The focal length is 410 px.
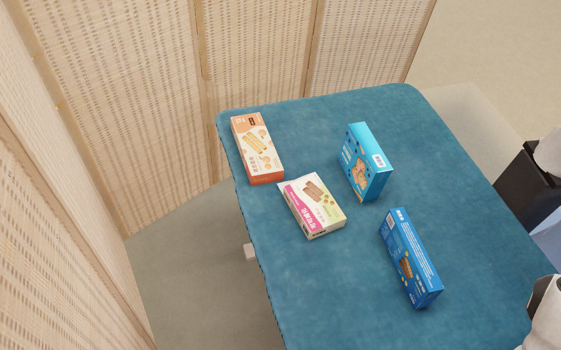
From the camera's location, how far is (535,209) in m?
1.31

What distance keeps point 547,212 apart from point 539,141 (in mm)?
250

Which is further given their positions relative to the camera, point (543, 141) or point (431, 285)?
point (543, 141)

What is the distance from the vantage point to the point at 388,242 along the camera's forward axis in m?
1.00

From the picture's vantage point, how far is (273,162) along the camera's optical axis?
110.4 cm

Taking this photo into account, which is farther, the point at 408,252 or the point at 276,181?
the point at 276,181

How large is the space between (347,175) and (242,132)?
0.32 m

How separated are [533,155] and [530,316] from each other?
699mm

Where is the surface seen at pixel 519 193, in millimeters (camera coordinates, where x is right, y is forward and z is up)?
(760, 1300, -58)

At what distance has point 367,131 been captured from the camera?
1066 millimetres

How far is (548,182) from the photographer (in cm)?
119.6

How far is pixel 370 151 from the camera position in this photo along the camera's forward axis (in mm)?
1025

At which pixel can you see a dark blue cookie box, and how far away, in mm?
(406, 239), 927 mm

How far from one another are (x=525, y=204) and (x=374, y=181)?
59.8 centimetres

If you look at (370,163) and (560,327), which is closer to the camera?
(560,327)

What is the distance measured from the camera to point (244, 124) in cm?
118.2

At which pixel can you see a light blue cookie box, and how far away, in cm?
(360, 163), 105.6 cm

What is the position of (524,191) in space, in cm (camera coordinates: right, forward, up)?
(76.3, 127.9, -5.2)

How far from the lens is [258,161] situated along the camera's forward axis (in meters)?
1.10
